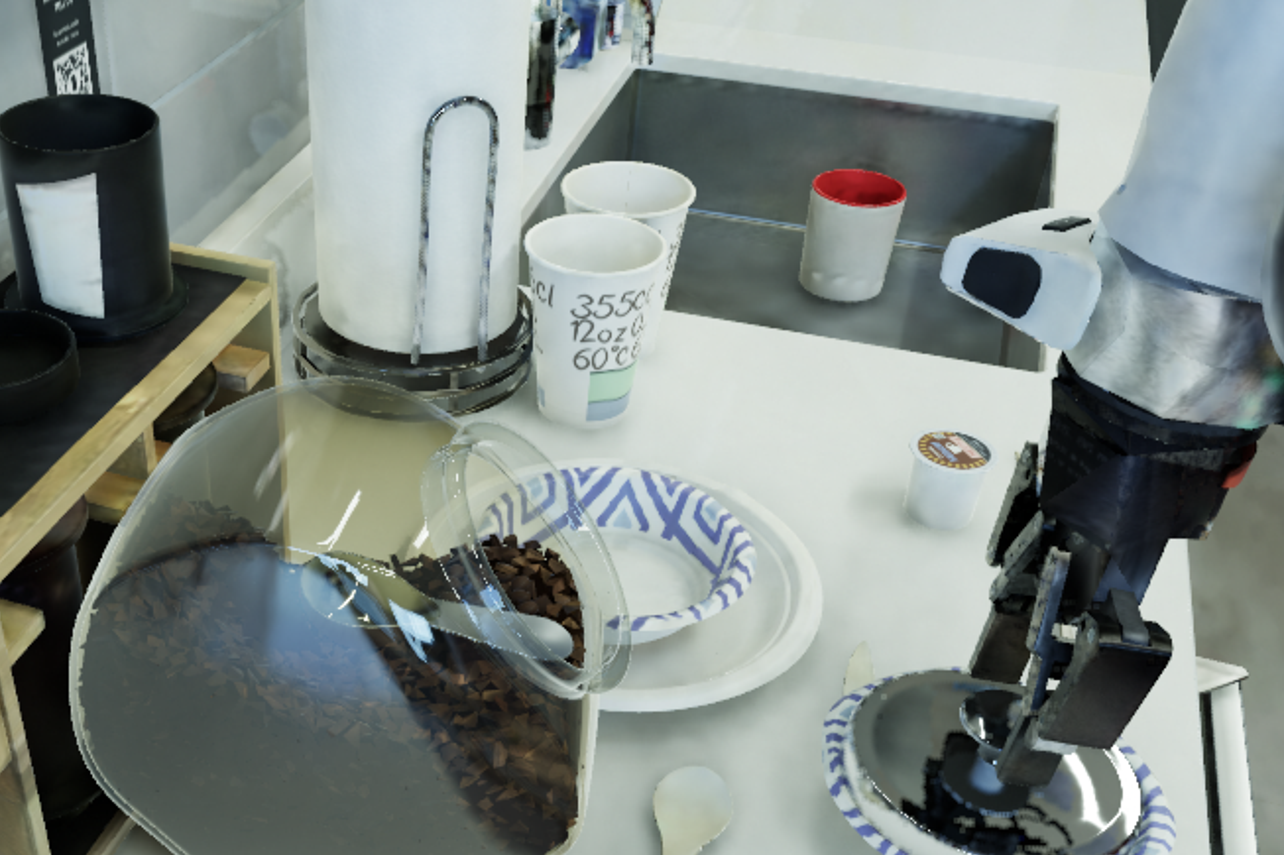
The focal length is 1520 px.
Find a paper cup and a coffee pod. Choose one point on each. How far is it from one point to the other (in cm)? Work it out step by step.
Paper cup: pixel (581, 352), depth ≈ 94.6 cm
Coffee pod: pixel (966, 456), depth ≈ 88.2 cm
Difference in the image plane ≈ 22.8 cm
Depth difference = 94.6 - 88.2 = 6.4 cm
Distance = √(difference in the image plane² + depth difference²) = √(22.8² + 6.4²) = 23.7 cm
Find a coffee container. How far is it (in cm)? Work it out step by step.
Pixel: (352, 706)
Edges: (92, 579), (597, 724)
Span in pixels = √((597 - 92)² + (724 - 579)²) = 525 px
Real span ≈ 20.9 cm
Distance = focal length · real span / span in pixels = 1520 · 20.9 / 525 = 60.5 cm
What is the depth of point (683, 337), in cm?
108.8
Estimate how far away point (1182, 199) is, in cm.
49.3
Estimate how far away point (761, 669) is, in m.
0.765
